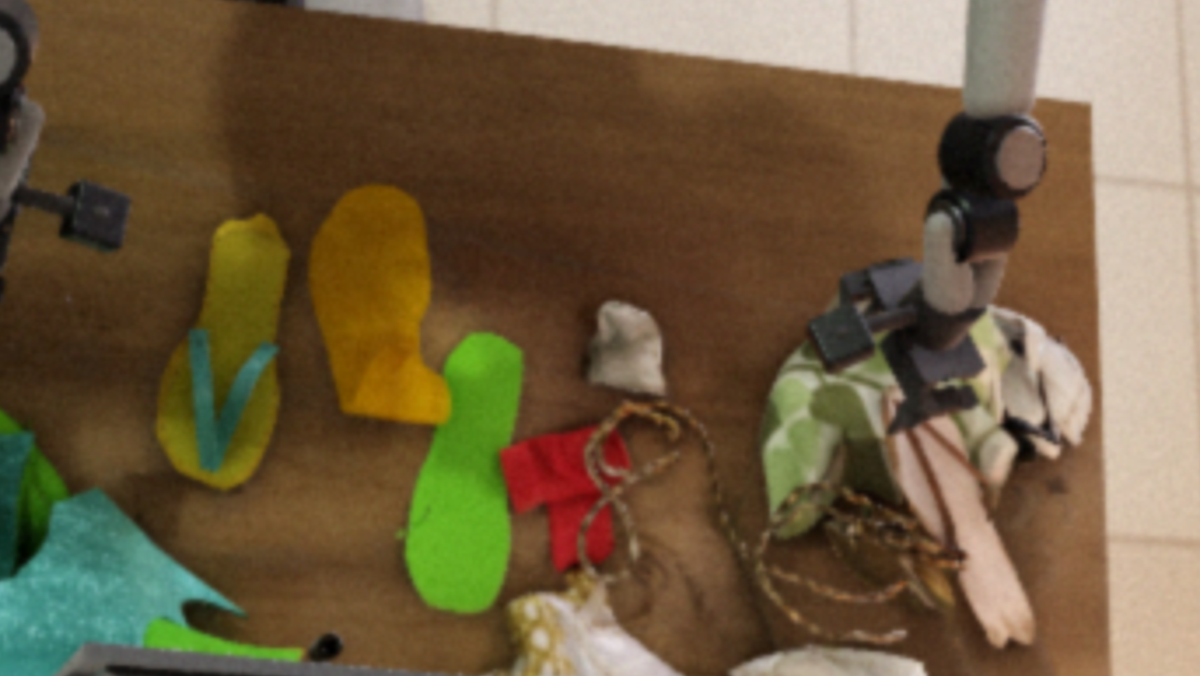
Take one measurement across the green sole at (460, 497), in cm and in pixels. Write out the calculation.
True span ≈ 23.2 cm
Edge pixels: (453, 612), (472, 336)
Apparent span = sqrt((472 - 453)^2 + (612 - 336)^2) = 277 px
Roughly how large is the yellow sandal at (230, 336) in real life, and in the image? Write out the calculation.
True span ≈ 22.3 cm
Edge pixels: (202, 479), (255, 214)
Apparent span = sqrt((255 - 202)^2 + (479 - 214)^2) = 270 px
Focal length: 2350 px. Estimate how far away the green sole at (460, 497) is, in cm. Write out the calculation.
Distance = focal length * true span / apparent span = 2350 * 23.2 / 277 = 196.8 cm
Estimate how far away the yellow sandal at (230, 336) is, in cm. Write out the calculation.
Distance = focal length * true span / apparent span = 2350 * 22.3 / 270 = 194.1 cm
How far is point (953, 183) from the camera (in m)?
1.764
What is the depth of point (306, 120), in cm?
201.1
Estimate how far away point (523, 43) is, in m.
2.088
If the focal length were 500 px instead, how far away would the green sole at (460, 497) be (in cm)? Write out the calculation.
Distance = focal length * true span / apparent span = 500 * 23.2 / 277 = 41.9 cm
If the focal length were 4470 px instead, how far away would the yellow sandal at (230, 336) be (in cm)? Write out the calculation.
Distance = focal length * true span / apparent span = 4470 * 22.3 / 270 = 369.2 cm
